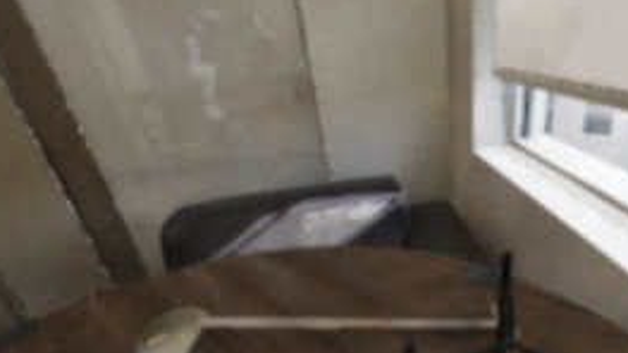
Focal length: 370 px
1. What's the depth of point (39, 113) in this frame (feet)?
Roughly 5.6 feet.
2. What's the depth of point (325, 201) in this frame (feet)?
Roughly 4.8 feet.
3. What's the depth of point (442, 234) in this frame (feet)?
Roughly 4.2 feet.
4. What's the depth of point (399, 108) in this frame (feet)?
Roughly 5.3 feet.
5. What's the depth of point (426, 87) in this frame (feet)?
Roughly 5.2 feet.
